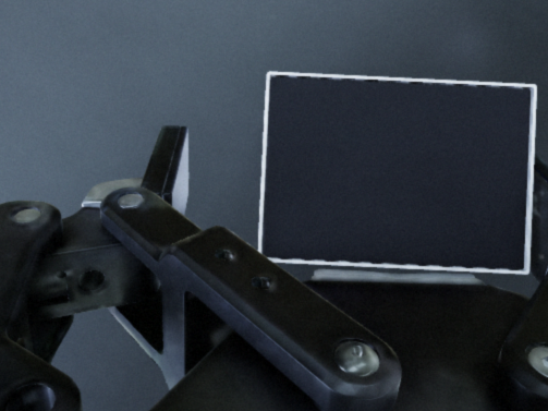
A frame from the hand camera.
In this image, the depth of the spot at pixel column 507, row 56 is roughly 0.290 m.
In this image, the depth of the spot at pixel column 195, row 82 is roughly 0.284 m.
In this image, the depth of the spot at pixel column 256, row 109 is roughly 0.287 m.
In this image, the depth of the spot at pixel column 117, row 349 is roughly 0.295 m.
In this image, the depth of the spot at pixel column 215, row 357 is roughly 0.085 m.
